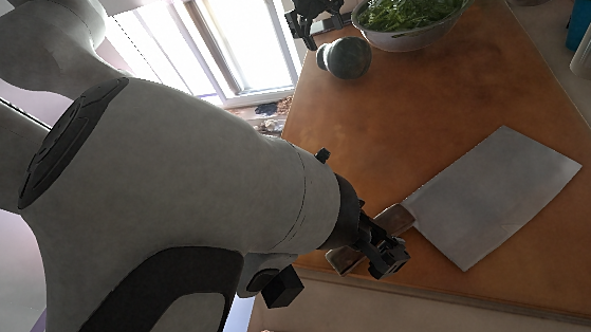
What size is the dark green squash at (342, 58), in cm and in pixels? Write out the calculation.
Actual span ≈ 13.1 cm
Edge pixels: (316, 58), (372, 58)
Apparent span = 372 − 316 = 56 px
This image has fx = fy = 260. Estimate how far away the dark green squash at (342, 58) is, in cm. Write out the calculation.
Distance = focal length × actual span / apparent span = 260 × 13.1 / 56 = 60.8 cm
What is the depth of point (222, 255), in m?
0.143
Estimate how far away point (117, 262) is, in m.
0.119
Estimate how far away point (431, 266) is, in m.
0.323
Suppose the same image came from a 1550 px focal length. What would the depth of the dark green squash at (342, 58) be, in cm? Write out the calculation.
Distance = focal length × actual span / apparent span = 1550 × 13.1 / 56 = 362.6 cm
